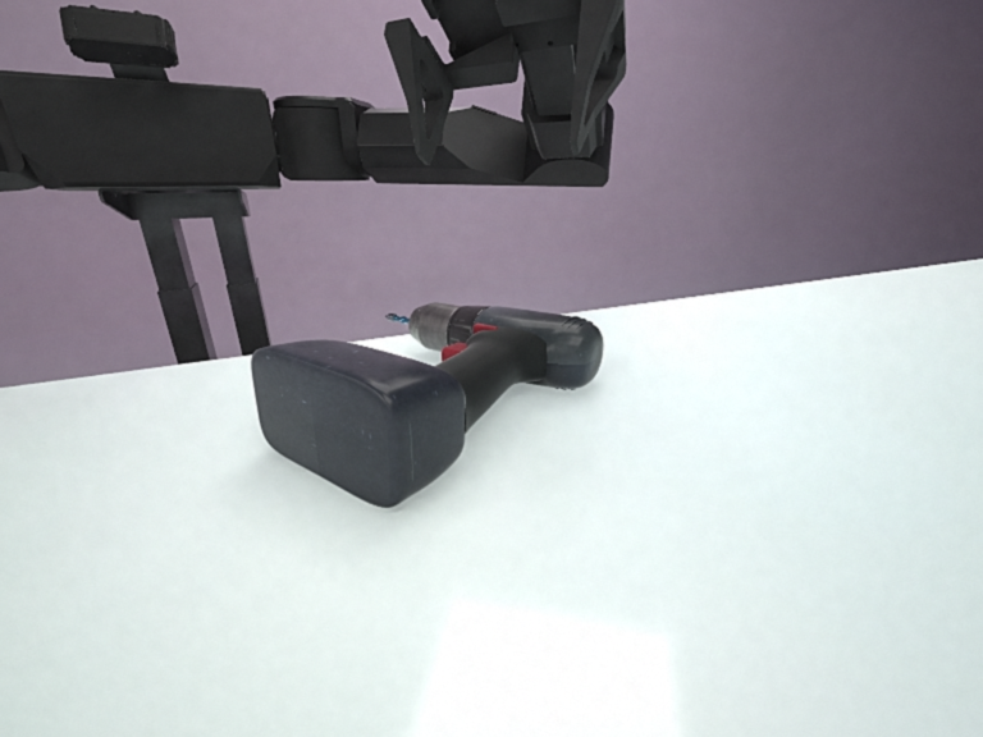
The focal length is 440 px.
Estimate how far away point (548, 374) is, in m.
0.30
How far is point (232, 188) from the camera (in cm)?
60.1
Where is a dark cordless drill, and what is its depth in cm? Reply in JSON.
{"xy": [342, 429], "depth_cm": 19.5}
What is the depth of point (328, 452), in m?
0.21
